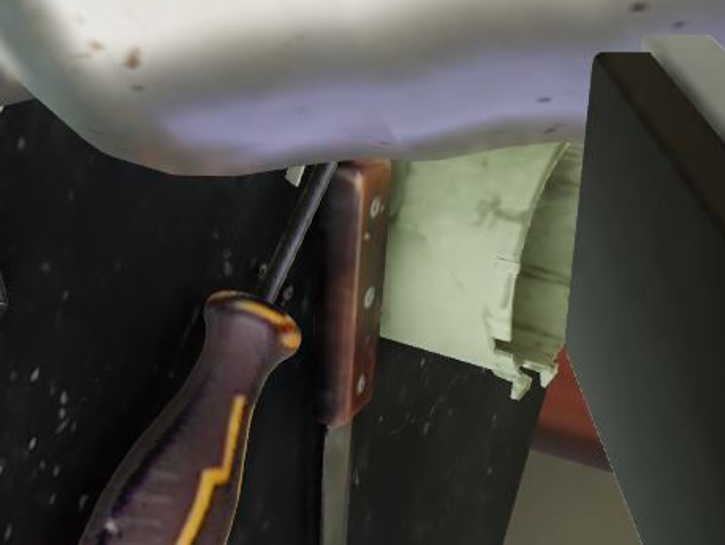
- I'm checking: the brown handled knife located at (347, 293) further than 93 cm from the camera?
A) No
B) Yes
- A)
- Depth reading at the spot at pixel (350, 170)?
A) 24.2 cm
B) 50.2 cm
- B)
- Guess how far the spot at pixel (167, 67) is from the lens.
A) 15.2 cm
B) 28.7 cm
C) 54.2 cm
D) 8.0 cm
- A)
